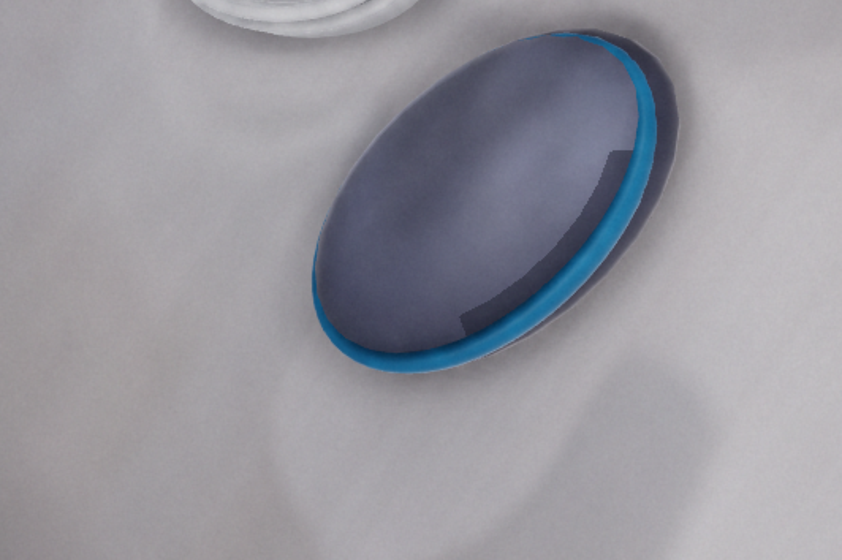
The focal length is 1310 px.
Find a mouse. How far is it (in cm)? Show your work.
Position in the image: (545, 136)
Opposite edges: (336, 347), (653, 55)
Size in the image = √((653 − 336)² + (347 − 55)²) = 431 px
Physical size ≈ 9.4 cm
Depth = focal length × physical size / size in the image = 1310 × 9.4 / 431 = 28.6 cm
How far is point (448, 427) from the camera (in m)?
0.305
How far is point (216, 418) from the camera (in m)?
0.334
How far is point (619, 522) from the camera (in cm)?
28.4
